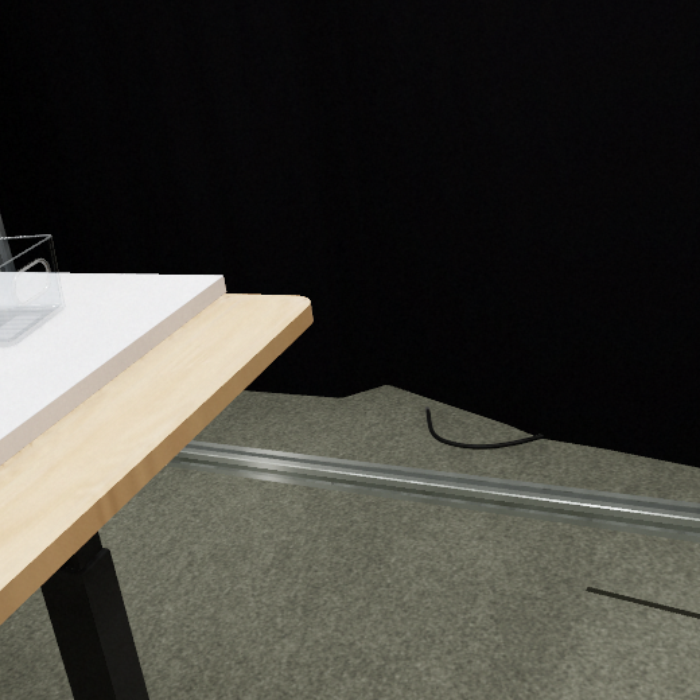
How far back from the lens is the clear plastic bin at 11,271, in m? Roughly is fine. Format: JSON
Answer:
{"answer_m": 0.8}
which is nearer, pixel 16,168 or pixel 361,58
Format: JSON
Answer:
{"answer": "pixel 361,58"}
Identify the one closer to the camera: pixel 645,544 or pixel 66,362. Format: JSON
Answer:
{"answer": "pixel 66,362"}
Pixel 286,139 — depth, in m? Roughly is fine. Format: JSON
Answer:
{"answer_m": 1.8}
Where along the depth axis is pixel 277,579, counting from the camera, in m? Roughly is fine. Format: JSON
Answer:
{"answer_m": 1.5}
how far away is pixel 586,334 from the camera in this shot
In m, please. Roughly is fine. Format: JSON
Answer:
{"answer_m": 1.7}
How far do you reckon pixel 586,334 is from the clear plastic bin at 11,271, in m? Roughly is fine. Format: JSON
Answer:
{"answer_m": 1.2}
